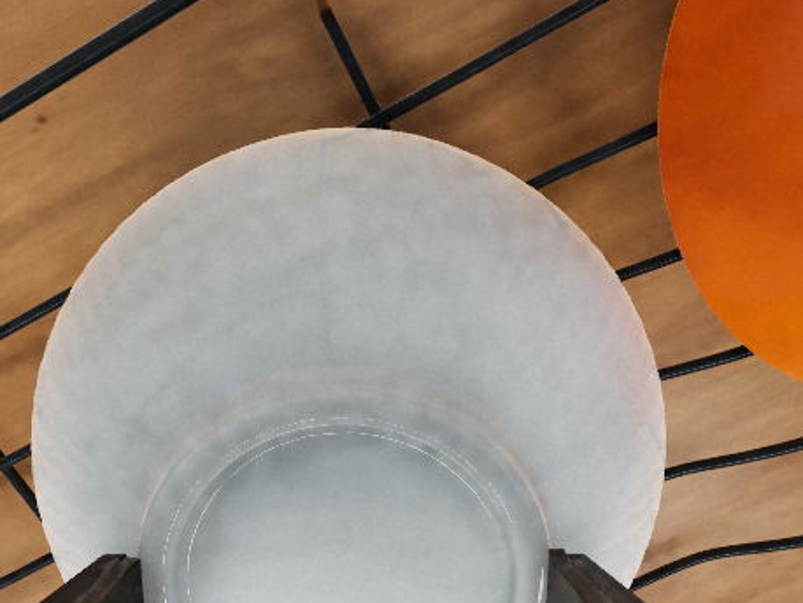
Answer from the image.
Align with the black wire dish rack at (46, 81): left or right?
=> left
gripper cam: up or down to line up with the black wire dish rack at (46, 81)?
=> up
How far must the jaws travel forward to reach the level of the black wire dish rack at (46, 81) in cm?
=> 5.5cm
